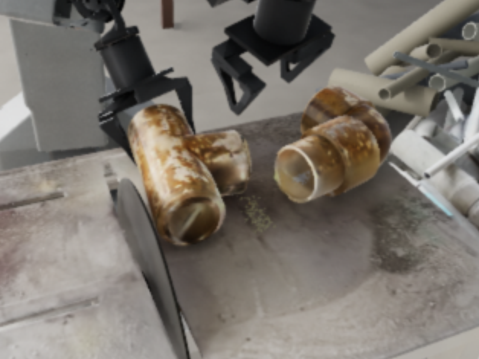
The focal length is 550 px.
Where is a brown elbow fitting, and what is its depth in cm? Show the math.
Position in the image: (324, 167)
Opposite edges: (302, 133), (373, 177)
Size in pixels = sqrt((373 - 302)**2 + (177 - 133)**2) = 84 px
Actual size ~ 10.7 cm
Depth = focal length * actual size / size in pixels = 550 * 10.7 / 84 = 70.1 cm
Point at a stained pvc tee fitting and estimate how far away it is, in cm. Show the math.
Position in the image: (202, 173)
Opposite edges: (143, 184), (248, 151)
Size in pixels = sqrt((248 - 143)**2 + (184 - 151)**2) = 110 px
Actual size ~ 13.4 cm
Depth = focal length * actual size / size in pixels = 550 * 13.4 / 110 = 67.0 cm
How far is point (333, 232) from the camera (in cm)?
67.4
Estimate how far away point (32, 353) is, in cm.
53.1
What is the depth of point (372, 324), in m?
0.562
